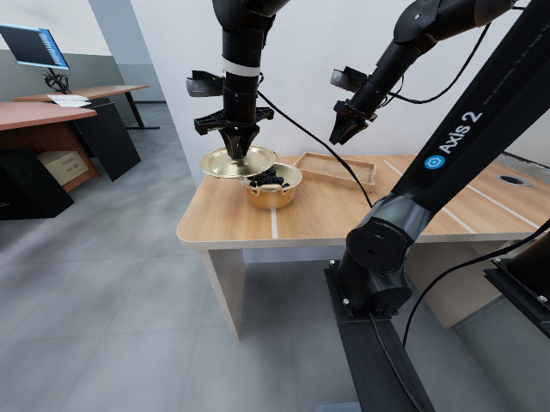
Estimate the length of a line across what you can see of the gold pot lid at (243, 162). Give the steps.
True size ≈ 16.6 cm
Edge pixels: (199, 162), (274, 162)
Size in pixels = 274 − 199 = 75 px
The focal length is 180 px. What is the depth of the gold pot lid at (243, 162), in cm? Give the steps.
Depth = focal length × true size / size in pixels = 180 × 16.6 / 75 = 39.8 cm
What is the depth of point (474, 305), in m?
0.76
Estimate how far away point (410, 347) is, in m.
0.84
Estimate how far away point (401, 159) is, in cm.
71.8
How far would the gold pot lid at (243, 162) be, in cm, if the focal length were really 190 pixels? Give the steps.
Depth = focal length × true size / size in pixels = 190 × 16.6 / 75 = 42.1 cm
